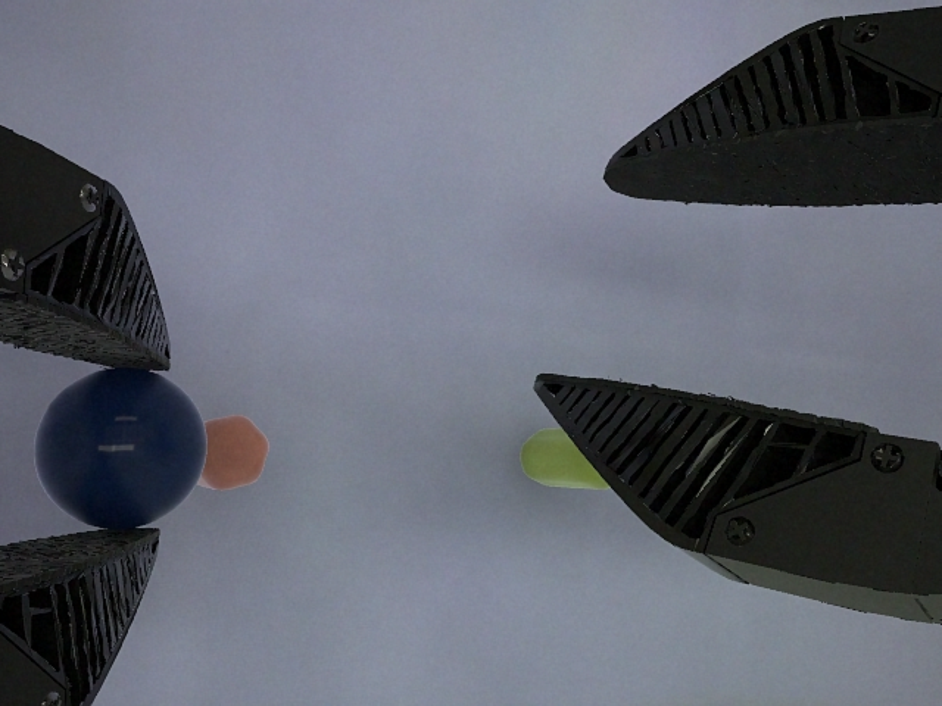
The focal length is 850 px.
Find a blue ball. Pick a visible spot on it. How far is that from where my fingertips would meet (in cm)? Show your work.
Where the fingertips would meet: at (147, 448), depth ≈ 19.3 cm
Blue ball: at (111, 452), depth ≈ 16.8 cm
Forward = object depth − fingertip depth = 16.8 − 19.3 = -2.5 cm
Right of the fingertips ≈ 0.2 cm
Down from the fingertips ≈ -0.2 cm
Straight-line distance = √(forward² + right² + down²) = √((-2.5)² + 0.2² + (-0.2)²) = 2.5 cm
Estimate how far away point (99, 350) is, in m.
0.17
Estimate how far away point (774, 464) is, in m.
0.14
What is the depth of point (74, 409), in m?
0.17
